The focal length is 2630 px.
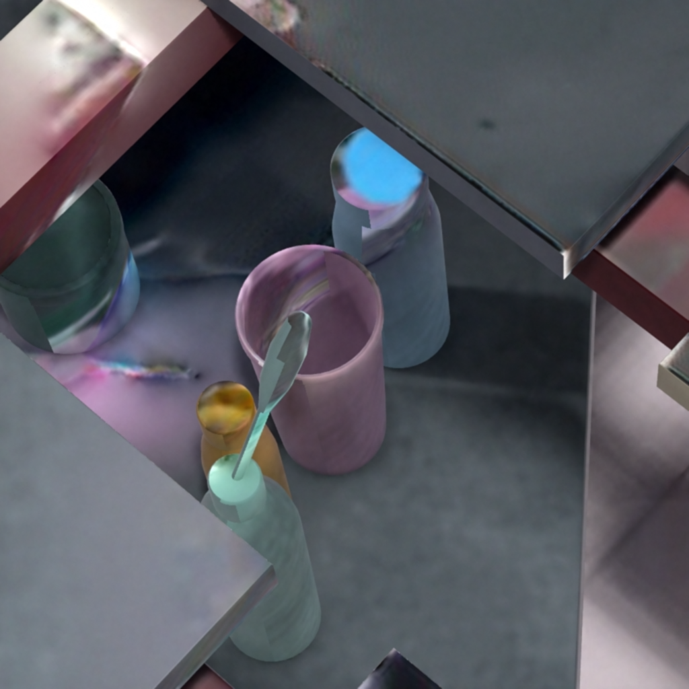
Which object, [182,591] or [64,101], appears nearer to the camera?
[182,591]

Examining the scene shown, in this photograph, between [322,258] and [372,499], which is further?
[372,499]

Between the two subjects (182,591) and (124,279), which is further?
(124,279)

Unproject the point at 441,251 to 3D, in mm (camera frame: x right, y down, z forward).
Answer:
(55, -52, 1489)

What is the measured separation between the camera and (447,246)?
161.8 centimetres

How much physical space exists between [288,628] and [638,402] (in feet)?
1.602

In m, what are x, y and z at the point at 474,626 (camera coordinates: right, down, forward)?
(0.075, 0.163, 1.519)

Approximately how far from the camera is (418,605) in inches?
60.10

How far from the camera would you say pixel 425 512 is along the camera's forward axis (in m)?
1.549

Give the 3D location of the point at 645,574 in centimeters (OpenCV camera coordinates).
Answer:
(20.9, 16.0, 182.2)

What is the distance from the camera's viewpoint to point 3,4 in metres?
1.712

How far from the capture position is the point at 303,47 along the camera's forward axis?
37.19 inches

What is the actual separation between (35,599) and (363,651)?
66.6 centimetres

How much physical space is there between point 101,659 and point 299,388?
573 millimetres

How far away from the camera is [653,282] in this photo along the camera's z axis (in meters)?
0.965

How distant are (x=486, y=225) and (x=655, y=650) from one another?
35.8 cm

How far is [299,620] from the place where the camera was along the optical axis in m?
1.467

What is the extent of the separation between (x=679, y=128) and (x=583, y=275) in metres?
0.098

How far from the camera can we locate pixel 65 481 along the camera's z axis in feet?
2.901

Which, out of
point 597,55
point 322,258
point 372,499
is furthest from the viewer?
point 372,499

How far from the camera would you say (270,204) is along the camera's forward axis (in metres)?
1.638

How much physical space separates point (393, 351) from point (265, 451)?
7.24 inches

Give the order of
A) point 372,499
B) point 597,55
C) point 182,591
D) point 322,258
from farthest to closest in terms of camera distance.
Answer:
point 372,499 > point 322,258 > point 597,55 > point 182,591
